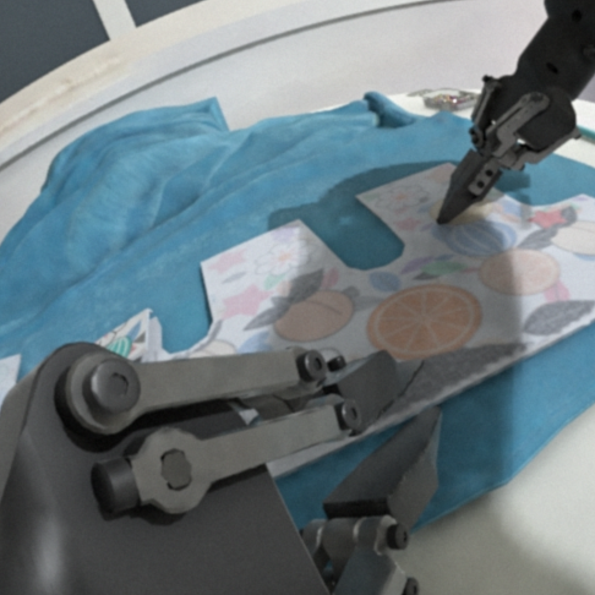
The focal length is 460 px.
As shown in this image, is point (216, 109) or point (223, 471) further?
point (216, 109)

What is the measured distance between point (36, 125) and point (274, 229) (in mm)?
658

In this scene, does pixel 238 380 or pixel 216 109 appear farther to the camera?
pixel 216 109

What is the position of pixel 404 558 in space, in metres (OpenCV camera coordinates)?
(0.040, 0.100, 0.151)

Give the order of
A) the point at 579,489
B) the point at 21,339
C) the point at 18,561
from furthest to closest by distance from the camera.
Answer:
the point at 21,339 > the point at 579,489 > the point at 18,561

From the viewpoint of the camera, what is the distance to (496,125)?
0.262 meters

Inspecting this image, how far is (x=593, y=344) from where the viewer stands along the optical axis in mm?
189

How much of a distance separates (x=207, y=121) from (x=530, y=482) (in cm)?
62.4

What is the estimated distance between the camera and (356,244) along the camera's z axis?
0.337 metres

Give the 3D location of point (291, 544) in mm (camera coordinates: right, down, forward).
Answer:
(-2, 42, 69)

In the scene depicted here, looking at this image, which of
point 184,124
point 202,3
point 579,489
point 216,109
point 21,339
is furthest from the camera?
point 202,3

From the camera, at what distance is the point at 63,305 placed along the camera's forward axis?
432mm

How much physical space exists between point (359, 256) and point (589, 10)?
234 millimetres

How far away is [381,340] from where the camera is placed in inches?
9.29

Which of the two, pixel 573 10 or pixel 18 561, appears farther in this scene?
pixel 573 10

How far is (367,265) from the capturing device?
30.8 centimetres

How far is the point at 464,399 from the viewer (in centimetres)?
19.2

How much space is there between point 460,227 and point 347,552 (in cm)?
26.5

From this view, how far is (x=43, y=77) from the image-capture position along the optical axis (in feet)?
2.324

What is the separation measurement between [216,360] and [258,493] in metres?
0.023

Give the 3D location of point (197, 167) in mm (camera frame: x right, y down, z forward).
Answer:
(-117, -153, 513)

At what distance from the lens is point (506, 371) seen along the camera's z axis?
0.196 metres

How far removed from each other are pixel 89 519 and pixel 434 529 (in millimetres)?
150
